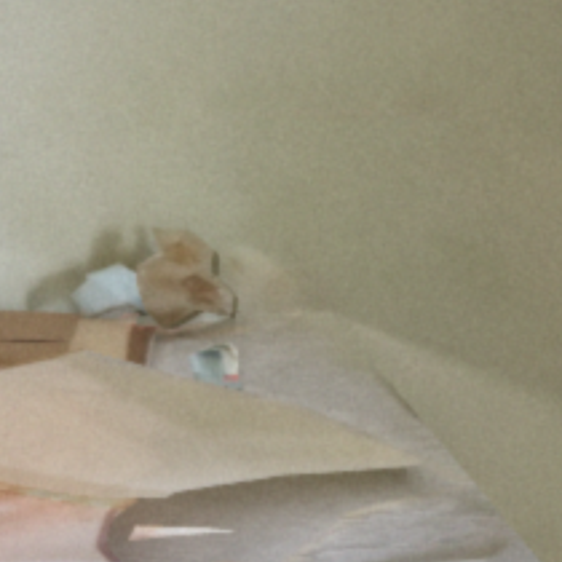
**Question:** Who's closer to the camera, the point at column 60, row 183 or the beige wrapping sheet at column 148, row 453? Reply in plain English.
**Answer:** The beige wrapping sheet at column 148, row 453 is in front.

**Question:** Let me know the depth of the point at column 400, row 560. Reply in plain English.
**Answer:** Somewhere near 71.8 cm.

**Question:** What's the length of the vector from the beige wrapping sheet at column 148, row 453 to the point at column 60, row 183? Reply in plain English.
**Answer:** I'd say 44.6 cm.

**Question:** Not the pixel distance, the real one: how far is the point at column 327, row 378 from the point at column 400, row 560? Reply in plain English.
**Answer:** Around 33.2 cm, point to point.

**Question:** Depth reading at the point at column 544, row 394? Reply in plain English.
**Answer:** The depth is 132.0 cm.

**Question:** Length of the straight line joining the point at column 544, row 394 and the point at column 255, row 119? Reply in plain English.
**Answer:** roughly 38.3 cm

